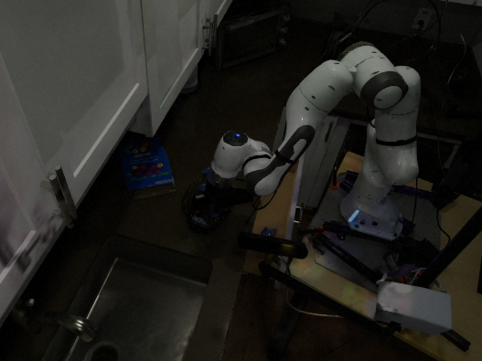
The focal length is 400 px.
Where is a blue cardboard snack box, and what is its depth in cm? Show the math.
Location: (150, 174)
Edge pixels: (124, 174), (168, 163)
Span in the image = sqrt((168 - 124)^2 + (174 - 163)^2) = 45 px
Actual span ≈ 17.7 cm
Distance = focal length * actual span / span in the image = 400 * 17.7 / 45 = 157.3 cm
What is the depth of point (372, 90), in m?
0.95
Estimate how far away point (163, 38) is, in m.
1.01
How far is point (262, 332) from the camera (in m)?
2.08
